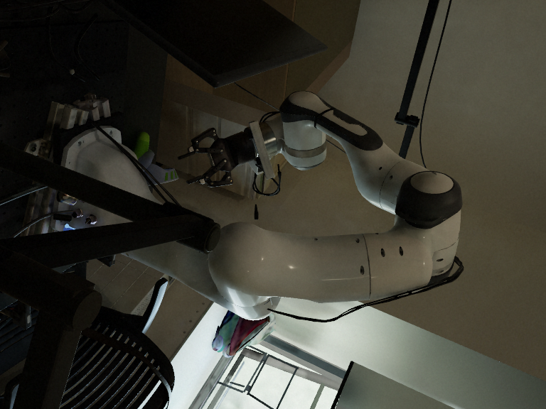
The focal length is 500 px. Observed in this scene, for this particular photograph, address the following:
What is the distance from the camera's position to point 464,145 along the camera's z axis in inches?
90.68

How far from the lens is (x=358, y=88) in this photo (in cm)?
236.6

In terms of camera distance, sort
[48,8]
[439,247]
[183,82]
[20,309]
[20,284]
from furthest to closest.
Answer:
[183,82] → [20,309] → [439,247] → [48,8] → [20,284]

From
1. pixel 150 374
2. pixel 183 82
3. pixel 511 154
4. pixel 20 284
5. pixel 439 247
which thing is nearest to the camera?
pixel 20 284

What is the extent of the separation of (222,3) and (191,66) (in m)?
0.26

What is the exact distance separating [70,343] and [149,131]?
934 millimetres

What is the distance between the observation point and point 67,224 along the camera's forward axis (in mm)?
869

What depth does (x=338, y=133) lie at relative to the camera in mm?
1032

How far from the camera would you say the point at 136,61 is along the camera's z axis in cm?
101.3

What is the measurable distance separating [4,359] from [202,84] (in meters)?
1.07

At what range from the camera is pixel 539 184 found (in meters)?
2.26

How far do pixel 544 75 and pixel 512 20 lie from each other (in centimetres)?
25.3

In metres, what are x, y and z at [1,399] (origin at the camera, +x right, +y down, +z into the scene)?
(-0.662, 0.476, 1.217)

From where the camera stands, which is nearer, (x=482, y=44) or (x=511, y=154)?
(x=482, y=44)

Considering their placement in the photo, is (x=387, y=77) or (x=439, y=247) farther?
(x=387, y=77)

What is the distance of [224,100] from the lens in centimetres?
177.1

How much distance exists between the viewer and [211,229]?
50.6 centimetres

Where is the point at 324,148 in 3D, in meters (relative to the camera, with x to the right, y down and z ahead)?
(0.119, -0.129, 1.165)

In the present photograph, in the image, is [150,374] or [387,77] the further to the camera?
[387,77]

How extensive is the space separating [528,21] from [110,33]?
1.65 meters

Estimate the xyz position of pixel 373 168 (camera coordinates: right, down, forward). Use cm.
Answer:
(19.7, -7.1, 99.5)

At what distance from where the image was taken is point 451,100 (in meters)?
2.21

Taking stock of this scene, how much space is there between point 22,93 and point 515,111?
76.98 inches
